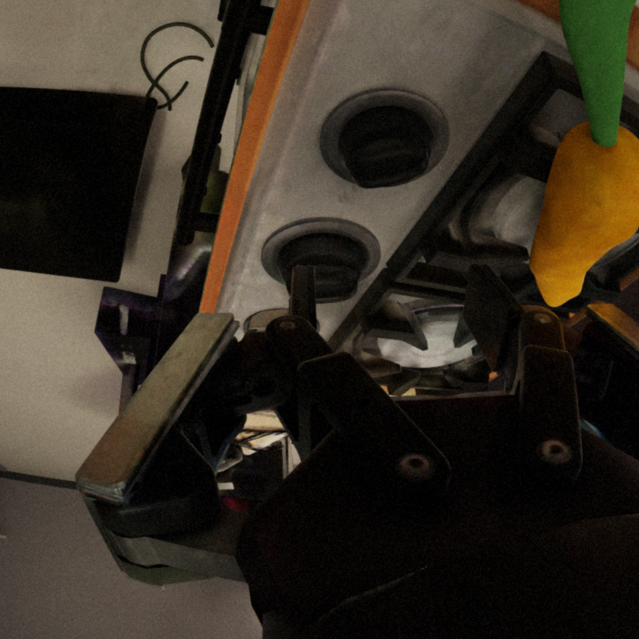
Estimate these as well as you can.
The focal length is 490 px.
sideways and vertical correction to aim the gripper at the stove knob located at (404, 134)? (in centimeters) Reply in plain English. 0.5cm to the right and 4.9cm up in the gripper frame.
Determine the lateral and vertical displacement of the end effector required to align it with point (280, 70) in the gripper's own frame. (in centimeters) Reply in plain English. The sideways and vertical offset from the gripper's axis to point (280, 70) is 3.9cm to the left and 7.1cm up.
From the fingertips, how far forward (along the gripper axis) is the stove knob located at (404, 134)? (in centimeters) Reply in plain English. Looks like 1.8cm.
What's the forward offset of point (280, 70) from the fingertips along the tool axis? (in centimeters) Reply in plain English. Still 3.5cm.
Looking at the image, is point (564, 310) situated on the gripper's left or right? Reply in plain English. Pretty sure it's right.
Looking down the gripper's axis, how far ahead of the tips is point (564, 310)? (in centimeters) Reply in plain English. Still 8.6cm.
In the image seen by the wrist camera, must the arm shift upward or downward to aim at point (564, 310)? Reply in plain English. I'd say down.
